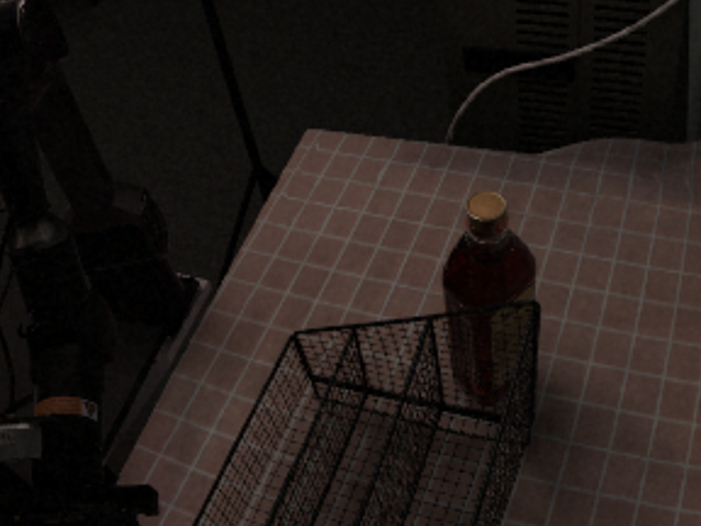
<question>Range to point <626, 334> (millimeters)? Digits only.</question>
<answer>804</answer>
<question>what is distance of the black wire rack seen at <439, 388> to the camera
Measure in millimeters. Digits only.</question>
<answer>708</answer>
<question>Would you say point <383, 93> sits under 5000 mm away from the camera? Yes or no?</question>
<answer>yes</answer>
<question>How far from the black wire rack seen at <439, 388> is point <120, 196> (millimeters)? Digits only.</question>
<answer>359</answer>
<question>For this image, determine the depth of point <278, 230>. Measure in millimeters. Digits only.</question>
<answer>982</answer>
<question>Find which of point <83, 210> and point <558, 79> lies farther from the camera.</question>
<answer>point <558, 79></answer>
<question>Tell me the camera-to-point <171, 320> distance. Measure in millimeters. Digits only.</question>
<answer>880</answer>
